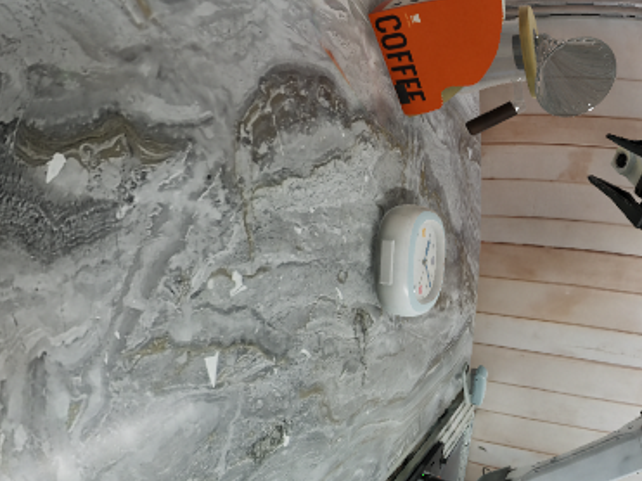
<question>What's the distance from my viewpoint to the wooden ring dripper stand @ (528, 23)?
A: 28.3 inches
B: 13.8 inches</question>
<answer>B</answer>
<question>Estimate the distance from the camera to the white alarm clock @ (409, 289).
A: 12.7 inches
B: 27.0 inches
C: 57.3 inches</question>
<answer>A</answer>
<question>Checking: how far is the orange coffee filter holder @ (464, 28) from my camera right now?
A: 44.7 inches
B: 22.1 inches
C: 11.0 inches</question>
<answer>C</answer>
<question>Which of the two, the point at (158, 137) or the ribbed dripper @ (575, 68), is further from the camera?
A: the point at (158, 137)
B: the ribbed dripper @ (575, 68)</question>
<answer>B</answer>
